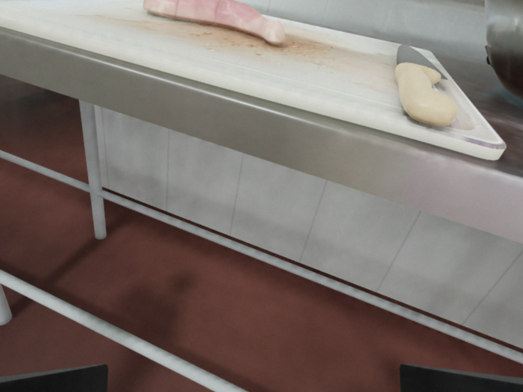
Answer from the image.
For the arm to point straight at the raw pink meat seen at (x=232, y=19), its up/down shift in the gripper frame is 28cm up.
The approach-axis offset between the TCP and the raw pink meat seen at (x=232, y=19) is 28cm.
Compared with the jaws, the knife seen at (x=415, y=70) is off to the right.
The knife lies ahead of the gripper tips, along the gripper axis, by 16cm.
